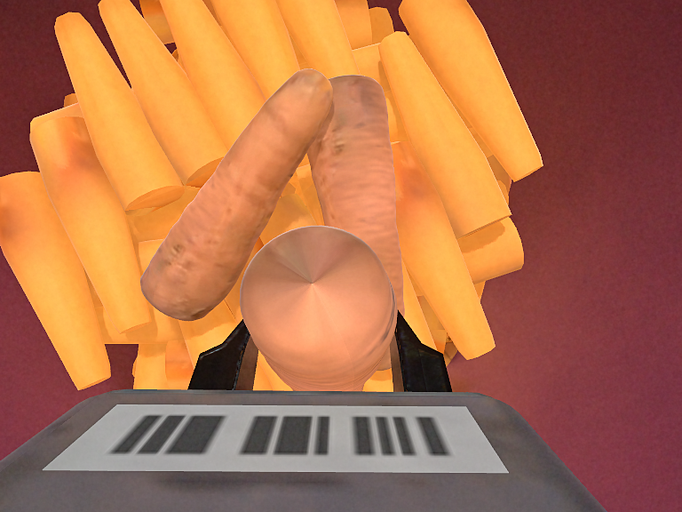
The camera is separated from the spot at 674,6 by 9 in.
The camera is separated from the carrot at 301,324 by 5 in.
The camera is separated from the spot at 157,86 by 13 in.
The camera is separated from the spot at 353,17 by 15 in.
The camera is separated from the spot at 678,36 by 10 in.
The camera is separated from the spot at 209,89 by 13 in.
